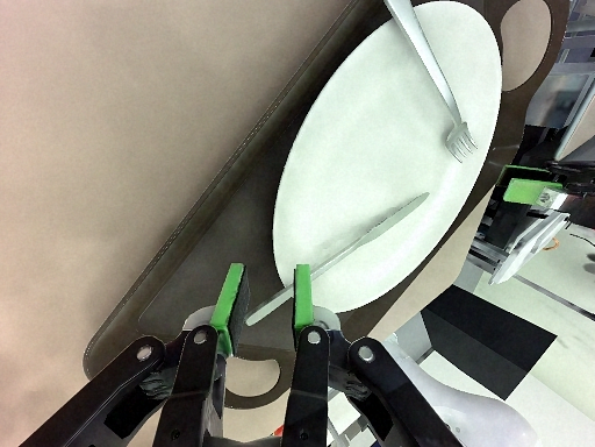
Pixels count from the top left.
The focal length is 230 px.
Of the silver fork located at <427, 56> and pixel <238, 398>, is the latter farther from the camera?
Yes
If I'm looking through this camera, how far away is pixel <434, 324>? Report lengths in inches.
Looks like 40.2 inches.
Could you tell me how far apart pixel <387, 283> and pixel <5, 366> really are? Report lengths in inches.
I get 12.1 inches.
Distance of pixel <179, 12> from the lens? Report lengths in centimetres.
It's roughly 9.7 centimetres from the lens.
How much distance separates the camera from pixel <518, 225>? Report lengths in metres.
I'd estimate 1.126 metres.
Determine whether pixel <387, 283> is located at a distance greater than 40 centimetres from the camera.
No
